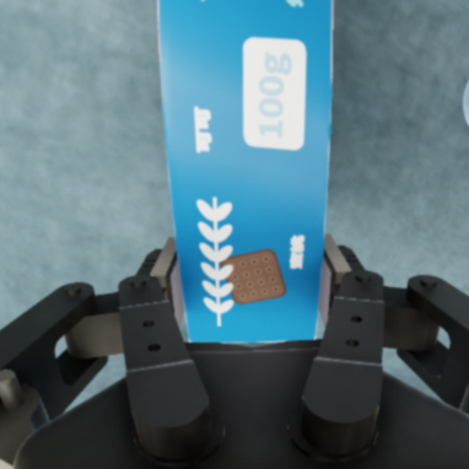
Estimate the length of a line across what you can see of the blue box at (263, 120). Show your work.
Actual span ≈ 4.8 cm
Edges: (163, 120), (331, 120)
Apparent span = 331 - 163 = 168 px
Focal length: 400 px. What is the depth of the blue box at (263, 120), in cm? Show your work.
Distance from the camera = focal length · actual span / apparent span = 400 · 4.8 / 168 = 11.4 cm
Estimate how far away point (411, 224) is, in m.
0.28
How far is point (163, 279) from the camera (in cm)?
11.7
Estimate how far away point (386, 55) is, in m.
0.24
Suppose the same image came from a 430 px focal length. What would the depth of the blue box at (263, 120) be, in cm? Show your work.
Distance from the camera = focal length · actual span / apparent span = 430 · 4.8 / 168 = 12.3 cm
